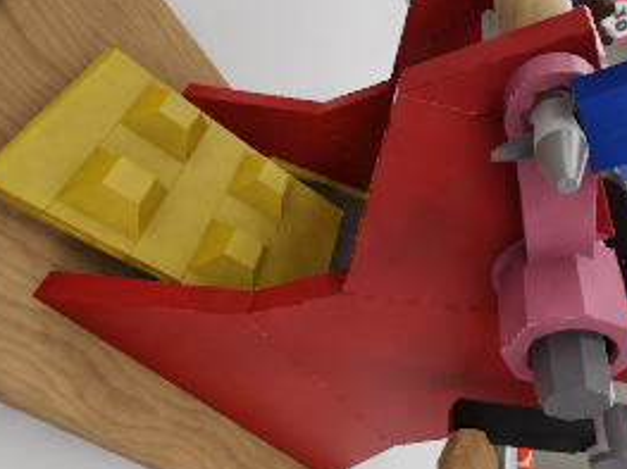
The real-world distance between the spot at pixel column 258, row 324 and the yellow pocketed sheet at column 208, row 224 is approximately 2.1 inches.
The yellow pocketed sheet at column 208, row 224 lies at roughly 8.1 inches from the camera.
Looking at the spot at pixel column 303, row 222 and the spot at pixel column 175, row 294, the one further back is the spot at pixel column 303, row 222.
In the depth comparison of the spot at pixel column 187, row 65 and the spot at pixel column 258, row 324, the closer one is the spot at pixel column 258, row 324.
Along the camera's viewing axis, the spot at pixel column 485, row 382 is 6.6 inches out.
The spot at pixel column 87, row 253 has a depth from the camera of 7.7 inches.
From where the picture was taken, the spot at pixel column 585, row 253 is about 4.2 inches away.
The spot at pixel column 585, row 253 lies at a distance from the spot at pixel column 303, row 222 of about 5.6 inches.
